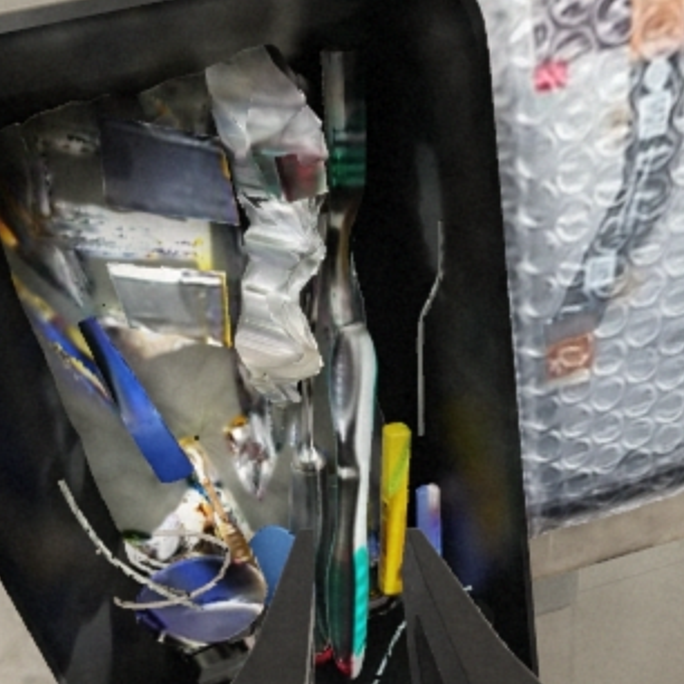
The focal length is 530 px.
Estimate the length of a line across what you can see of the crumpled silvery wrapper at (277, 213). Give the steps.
Actual size: about 8.3 cm
Endpoints: (259, 44), (298, 402)
Size in pixels = sqrt((298 - 259)^2 + (402 - 44)^2) = 360 px
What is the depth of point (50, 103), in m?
0.11
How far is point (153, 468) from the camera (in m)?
0.14
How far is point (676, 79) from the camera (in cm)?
12.0
